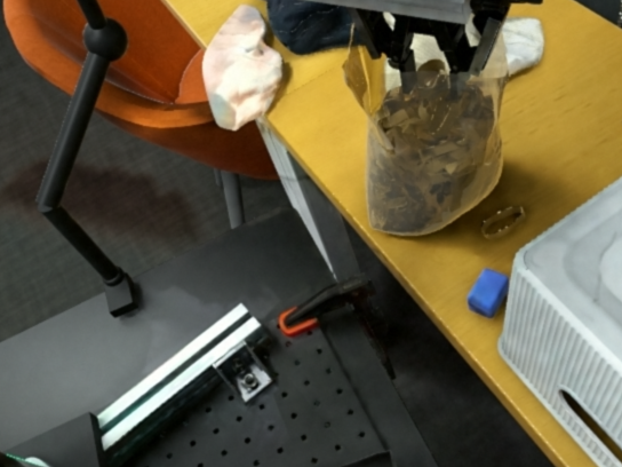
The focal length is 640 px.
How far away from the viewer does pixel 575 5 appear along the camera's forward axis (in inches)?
35.60

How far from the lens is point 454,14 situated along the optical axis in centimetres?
41.6

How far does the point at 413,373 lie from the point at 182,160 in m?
1.016

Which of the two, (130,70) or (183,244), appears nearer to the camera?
(130,70)

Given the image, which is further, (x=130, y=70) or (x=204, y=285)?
(x=130, y=70)

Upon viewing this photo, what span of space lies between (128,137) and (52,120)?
0.338 meters

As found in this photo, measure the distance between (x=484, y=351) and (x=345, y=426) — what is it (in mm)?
158

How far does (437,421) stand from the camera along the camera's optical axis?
4.418 feet

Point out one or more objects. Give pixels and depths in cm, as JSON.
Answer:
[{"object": "light pink cloth", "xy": [233, 64], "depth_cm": 96.6}]

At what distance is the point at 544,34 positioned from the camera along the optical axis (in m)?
0.883

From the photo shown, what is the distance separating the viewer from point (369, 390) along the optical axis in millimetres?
635

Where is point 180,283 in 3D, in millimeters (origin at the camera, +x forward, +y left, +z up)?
(778, 156, -60)

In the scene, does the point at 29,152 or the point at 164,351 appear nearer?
the point at 164,351

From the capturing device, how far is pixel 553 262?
494mm

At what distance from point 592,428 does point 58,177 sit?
0.565 m

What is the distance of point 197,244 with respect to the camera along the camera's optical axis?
180.5cm

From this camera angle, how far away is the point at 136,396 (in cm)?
63.7

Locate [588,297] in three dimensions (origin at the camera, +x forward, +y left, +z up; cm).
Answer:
(47.0, -20.9, -4.8)
